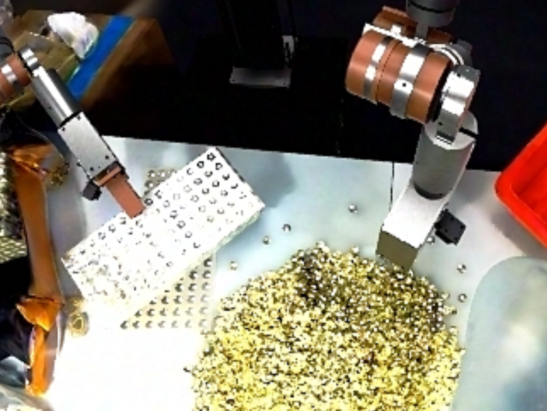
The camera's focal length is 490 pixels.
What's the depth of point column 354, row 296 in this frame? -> 672 mm
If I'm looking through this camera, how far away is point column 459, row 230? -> 541 mm
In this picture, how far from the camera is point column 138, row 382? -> 669 mm
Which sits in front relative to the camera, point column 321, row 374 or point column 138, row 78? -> Point column 321, row 374
